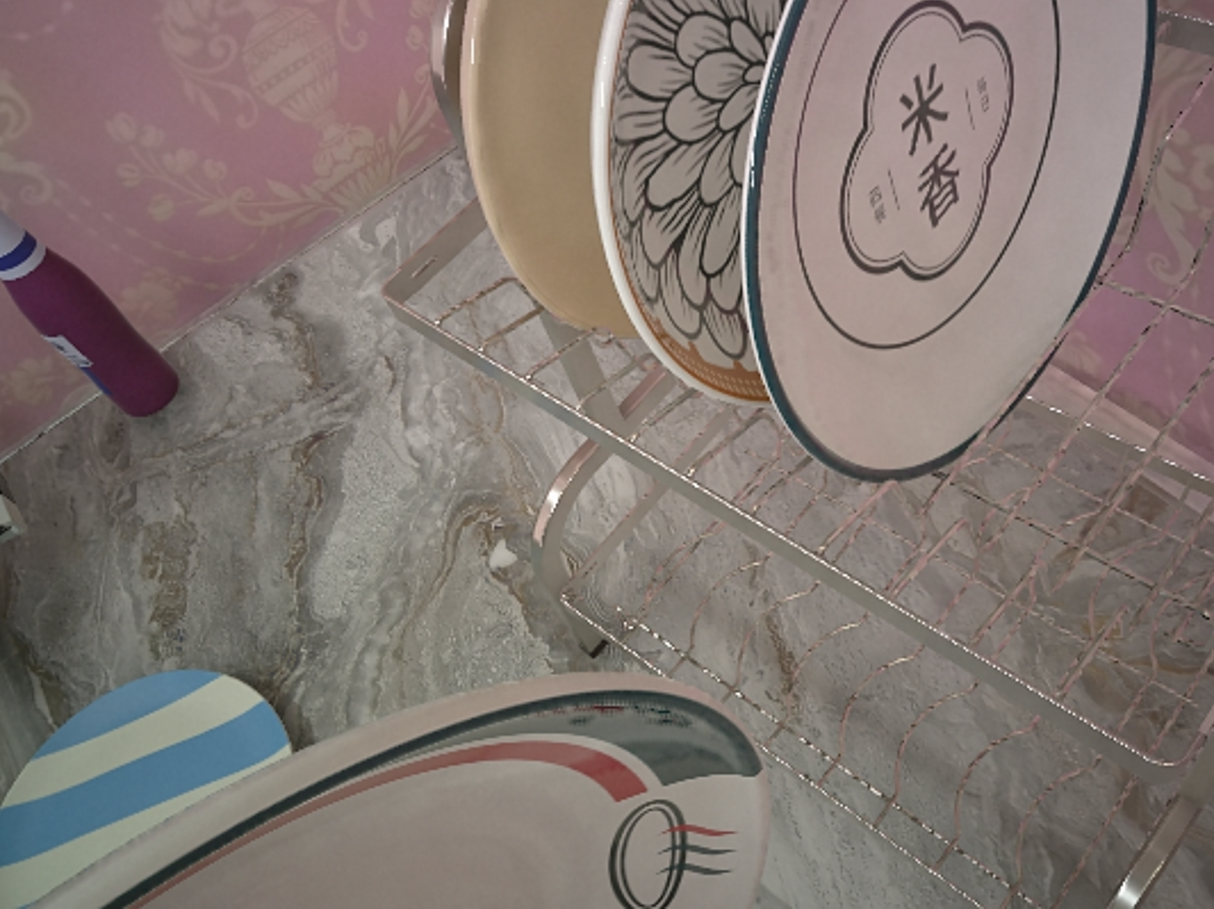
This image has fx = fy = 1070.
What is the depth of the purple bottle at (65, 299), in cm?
74.8
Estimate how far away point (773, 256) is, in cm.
28.5
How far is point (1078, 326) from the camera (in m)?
0.657
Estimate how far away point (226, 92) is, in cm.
88.6
